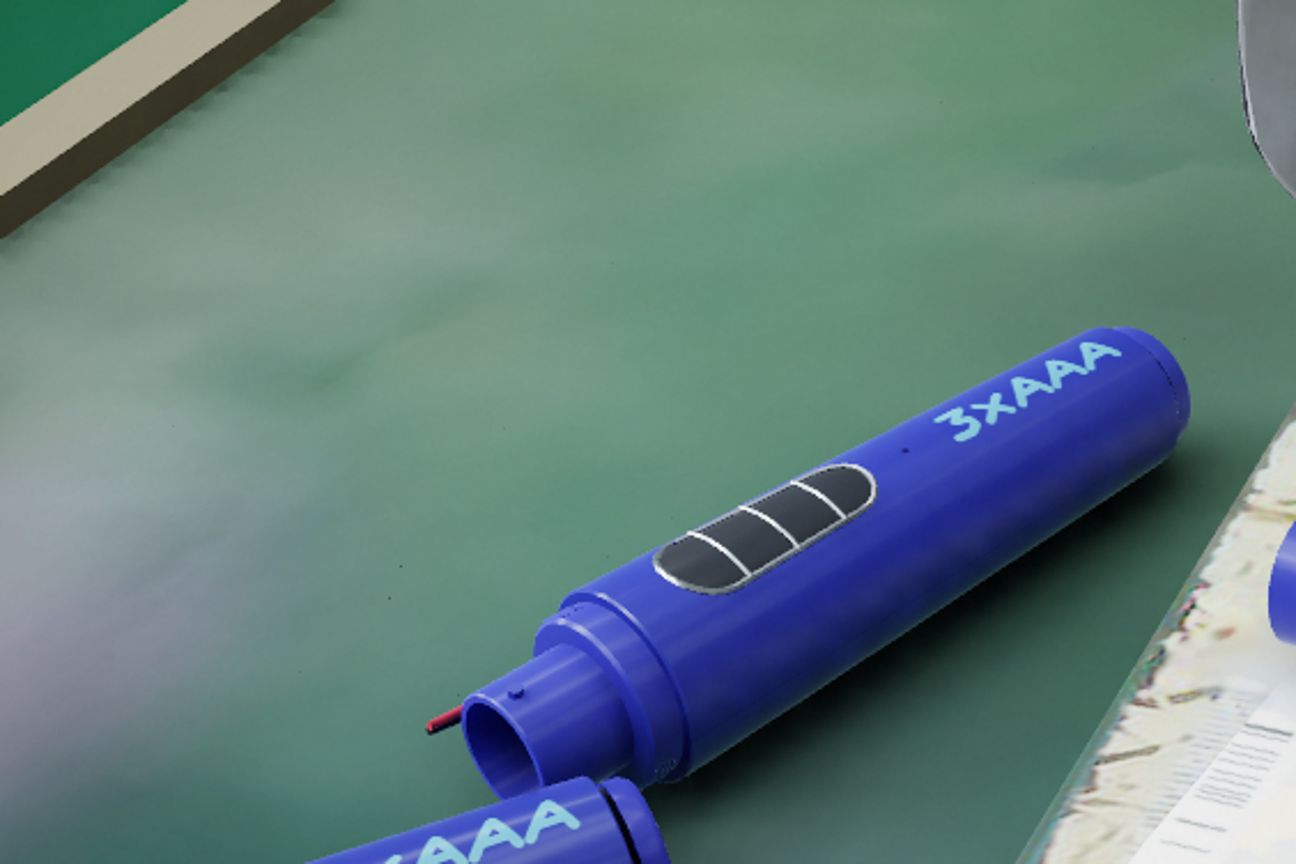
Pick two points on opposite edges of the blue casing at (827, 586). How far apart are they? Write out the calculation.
Physical size: about 3.7 cm
Edge pixels: (766, 491), (871, 654)
Size in pixels = sqrt((871 - 766)^2 + (654 - 491)^2) = 194 px
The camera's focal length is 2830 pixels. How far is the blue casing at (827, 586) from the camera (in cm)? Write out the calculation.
Distance = focal length * physical size / size in pixels = 2830 * 3.7 / 194 = 54.0 cm
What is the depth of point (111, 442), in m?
0.706
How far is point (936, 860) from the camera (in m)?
0.504
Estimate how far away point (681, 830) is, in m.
0.525
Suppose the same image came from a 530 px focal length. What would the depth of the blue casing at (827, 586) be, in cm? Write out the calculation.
Distance = focal length * physical size / size in pixels = 530 * 3.7 / 194 = 10.1 cm
